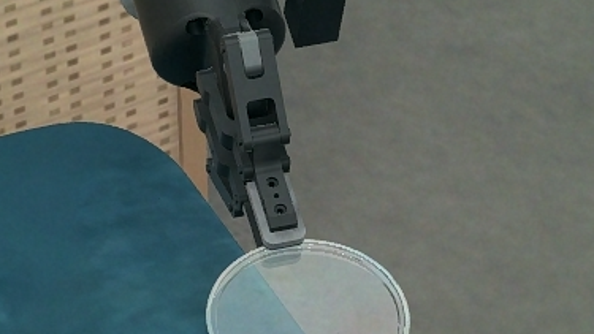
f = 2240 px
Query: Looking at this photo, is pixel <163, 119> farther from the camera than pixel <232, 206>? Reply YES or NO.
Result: YES
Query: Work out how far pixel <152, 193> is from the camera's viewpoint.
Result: From where the picture was taken, pixel <152, 193> is about 1.38 m away.
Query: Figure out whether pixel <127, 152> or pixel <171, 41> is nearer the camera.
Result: Of the two, pixel <171, 41> and pixel <127, 152>, the one nearest the camera is pixel <171, 41>.
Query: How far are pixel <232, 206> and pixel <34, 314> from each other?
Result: Pixel <232, 206> and pixel <34, 314> sit about 0.17 m from each other.
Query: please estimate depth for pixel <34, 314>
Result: Measured from the camera, pixel <34, 314> is 1.29 m away.
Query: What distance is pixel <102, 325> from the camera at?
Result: The depth of pixel <102, 325> is 1.28 m.
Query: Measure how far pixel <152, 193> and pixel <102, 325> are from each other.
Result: The straight-line distance between pixel <152, 193> and pixel <102, 325> is 0.12 m.
